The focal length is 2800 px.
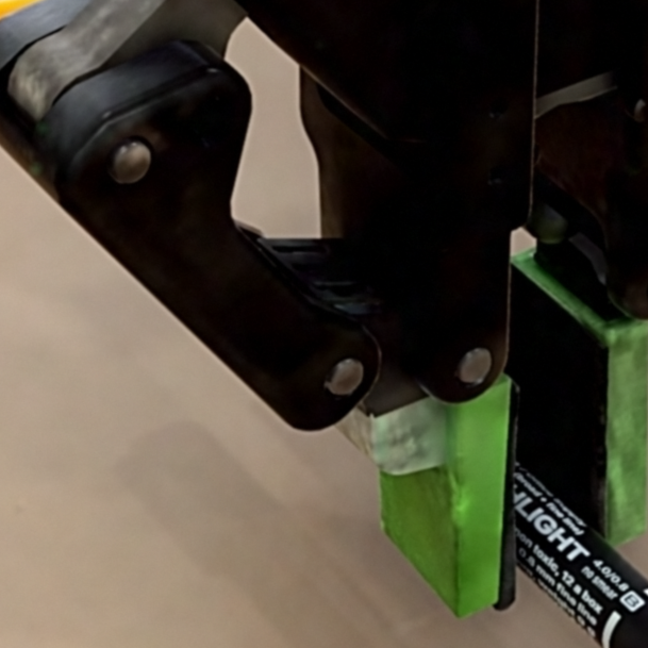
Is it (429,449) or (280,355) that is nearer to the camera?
(280,355)

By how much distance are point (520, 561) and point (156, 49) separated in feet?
0.34

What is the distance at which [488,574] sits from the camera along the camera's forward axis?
0.37 m

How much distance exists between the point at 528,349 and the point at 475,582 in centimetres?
3.2

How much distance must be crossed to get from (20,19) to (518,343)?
0.311 ft

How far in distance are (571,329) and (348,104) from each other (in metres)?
0.06

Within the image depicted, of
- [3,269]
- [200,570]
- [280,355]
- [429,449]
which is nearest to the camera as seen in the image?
[280,355]

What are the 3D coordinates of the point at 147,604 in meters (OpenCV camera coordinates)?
(-0.025, 0.040, 0.403)

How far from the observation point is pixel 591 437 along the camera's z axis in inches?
14.45

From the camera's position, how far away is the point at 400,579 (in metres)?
0.41

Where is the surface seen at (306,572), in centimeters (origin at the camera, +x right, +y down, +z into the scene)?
(-0.2, 3.6, 40.7)

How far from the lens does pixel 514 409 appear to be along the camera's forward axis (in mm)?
353

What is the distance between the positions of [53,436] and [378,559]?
5.9 cm

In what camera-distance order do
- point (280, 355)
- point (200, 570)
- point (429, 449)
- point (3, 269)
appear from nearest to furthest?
point (280, 355), point (429, 449), point (200, 570), point (3, 269)

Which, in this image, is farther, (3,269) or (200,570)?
(3,269)

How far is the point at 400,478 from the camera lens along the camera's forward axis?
371 millimetres

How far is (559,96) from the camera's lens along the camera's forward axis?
330 mm

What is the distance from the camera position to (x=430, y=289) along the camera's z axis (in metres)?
0.33

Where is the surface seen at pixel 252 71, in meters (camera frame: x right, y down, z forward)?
(-0.013, -0.046, 0.515)

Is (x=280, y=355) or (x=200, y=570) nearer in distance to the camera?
(x=280, y=355)

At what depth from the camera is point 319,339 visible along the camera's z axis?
0.33m

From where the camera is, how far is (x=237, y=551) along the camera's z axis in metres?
0.41
